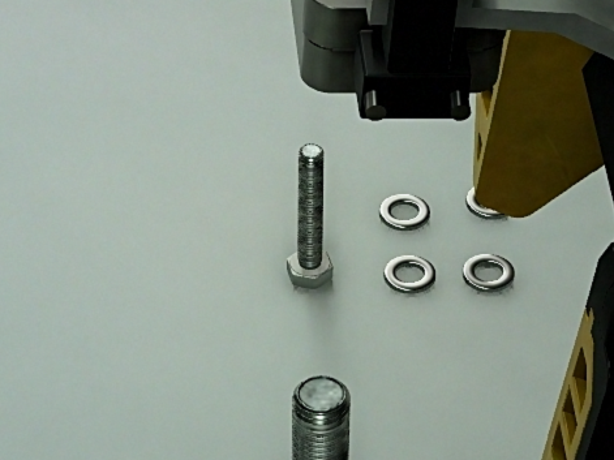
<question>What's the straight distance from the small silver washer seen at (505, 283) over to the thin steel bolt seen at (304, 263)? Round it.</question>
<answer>8 cm</answer>
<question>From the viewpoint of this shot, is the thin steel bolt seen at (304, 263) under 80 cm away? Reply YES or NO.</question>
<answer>NO</answer>
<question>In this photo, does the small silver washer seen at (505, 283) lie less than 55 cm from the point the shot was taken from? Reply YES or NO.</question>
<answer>NO</answer>
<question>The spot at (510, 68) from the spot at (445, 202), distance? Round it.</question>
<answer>48 cm</answer>
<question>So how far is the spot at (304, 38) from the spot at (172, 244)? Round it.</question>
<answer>55 cm</answer>
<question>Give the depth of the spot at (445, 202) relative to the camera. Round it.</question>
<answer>117 cm</answer>
